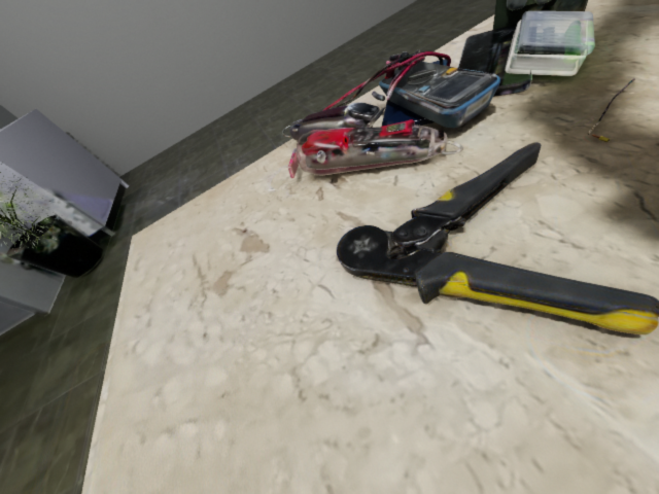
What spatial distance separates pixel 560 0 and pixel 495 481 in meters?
0.478

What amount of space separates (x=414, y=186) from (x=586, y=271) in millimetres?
130

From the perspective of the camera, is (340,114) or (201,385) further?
(340,114)

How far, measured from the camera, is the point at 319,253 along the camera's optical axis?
0.220 meters

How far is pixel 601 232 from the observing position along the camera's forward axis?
15.3cm

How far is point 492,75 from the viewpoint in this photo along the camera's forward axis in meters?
0.230

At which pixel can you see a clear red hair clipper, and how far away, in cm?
(368, 152), 23.6 cm

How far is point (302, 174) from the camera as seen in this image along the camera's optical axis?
1.005 feet

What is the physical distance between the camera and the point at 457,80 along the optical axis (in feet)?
0.808

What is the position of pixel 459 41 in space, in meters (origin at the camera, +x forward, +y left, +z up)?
(0.375, -0.194, 0.306)

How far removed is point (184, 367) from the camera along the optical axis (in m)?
0.198

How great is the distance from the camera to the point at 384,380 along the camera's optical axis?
0.145 metres

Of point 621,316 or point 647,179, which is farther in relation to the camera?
point 647,179

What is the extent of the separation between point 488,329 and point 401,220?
0.334 ft

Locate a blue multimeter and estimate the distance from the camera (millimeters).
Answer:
(436,96), 245 millimeters

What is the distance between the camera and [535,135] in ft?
0.708

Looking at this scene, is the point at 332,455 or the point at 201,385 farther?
the point at 201,385

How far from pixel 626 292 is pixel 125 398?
32.6cm

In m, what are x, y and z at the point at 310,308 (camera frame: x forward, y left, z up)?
(0.191, 0.014, -0.046)

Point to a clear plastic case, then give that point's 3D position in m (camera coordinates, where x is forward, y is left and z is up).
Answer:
(543, 33), at (0.244, -0.207, 0.207)
